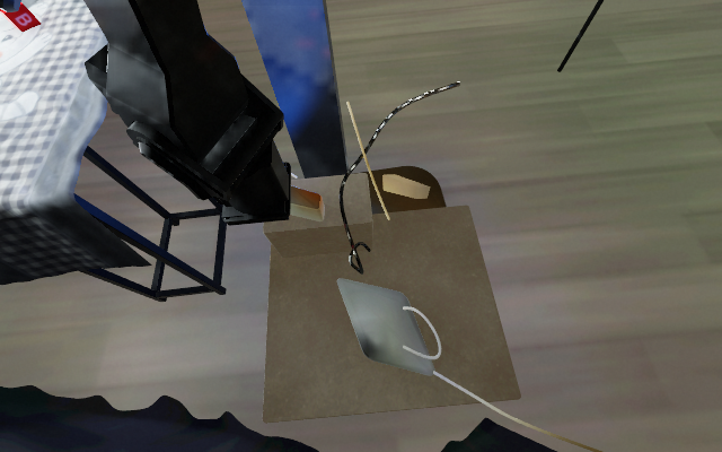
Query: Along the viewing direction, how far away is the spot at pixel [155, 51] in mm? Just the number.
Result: 160
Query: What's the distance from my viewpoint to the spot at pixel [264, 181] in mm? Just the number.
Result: 274
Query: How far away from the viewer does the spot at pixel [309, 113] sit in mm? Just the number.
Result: 790
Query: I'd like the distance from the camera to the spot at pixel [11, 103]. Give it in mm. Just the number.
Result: 413
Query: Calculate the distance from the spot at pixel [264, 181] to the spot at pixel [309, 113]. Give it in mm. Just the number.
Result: 572
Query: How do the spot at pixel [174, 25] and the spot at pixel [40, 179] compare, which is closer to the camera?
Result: spot at pixel [174, 25]
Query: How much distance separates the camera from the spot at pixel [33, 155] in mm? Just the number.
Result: 372
